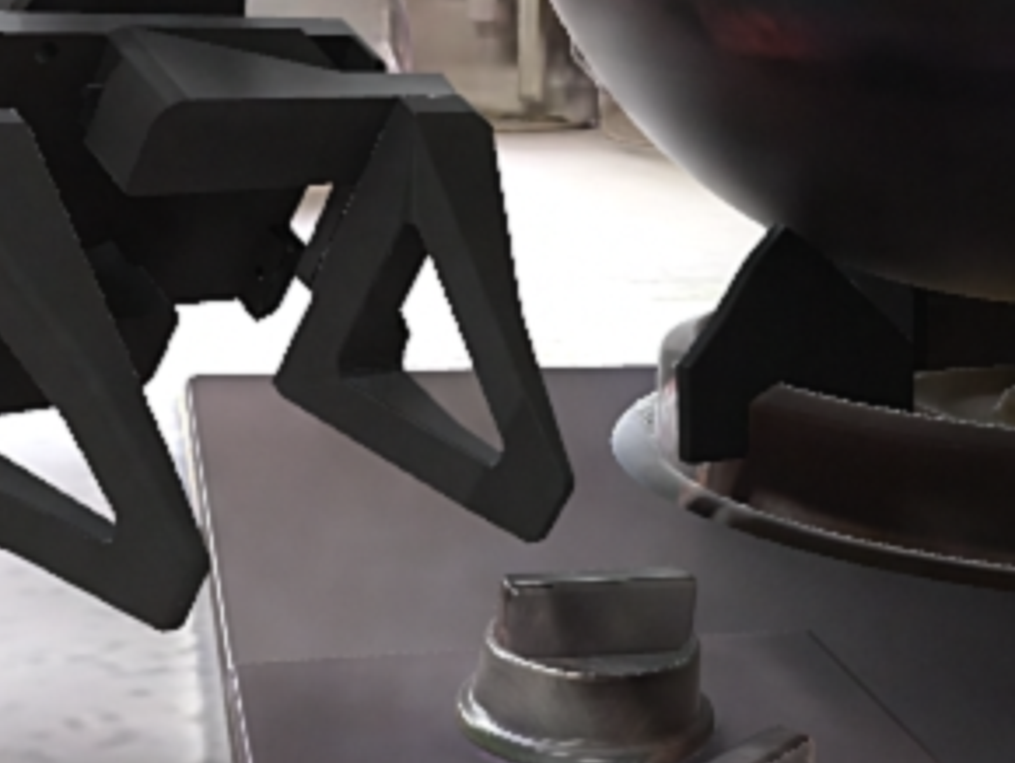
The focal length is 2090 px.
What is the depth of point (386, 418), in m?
0.382
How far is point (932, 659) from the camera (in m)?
0.405
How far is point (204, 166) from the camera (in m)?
0.358
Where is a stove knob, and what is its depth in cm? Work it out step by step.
Position in the image: (551, 701)
Opposite edges: (473, 678), (699, 668)
Size in pixels = sqrt((699 - 473)**2 + (678 - 668)**2) = 226 px
True size ~ 3.9 cm
Distance = focal length * true size / size in pixels = 2090 * 3.9 / 226 = 36.1 cm
